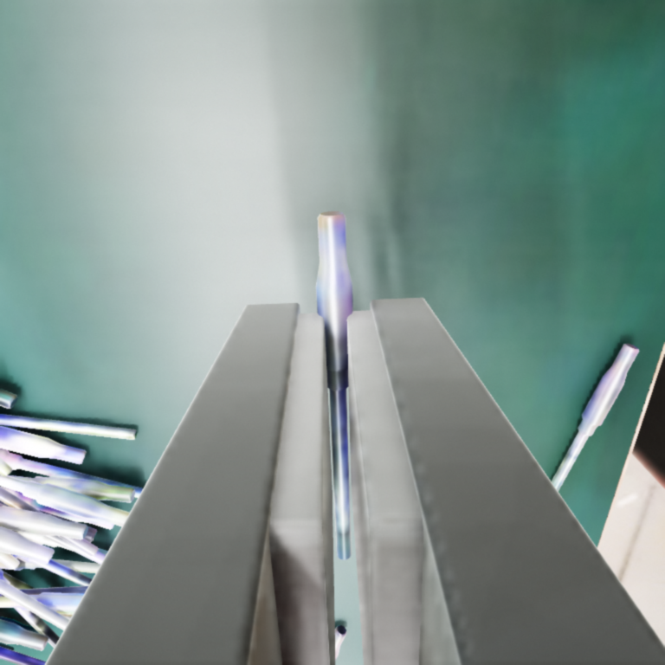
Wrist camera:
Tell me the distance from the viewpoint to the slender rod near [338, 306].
5.8cm
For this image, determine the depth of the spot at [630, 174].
9.3cm
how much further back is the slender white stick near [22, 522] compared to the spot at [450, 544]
8.1cm
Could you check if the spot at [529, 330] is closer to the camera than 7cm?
no
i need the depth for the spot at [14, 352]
10.5cm
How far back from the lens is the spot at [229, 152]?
9.1cm
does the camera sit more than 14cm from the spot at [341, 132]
no
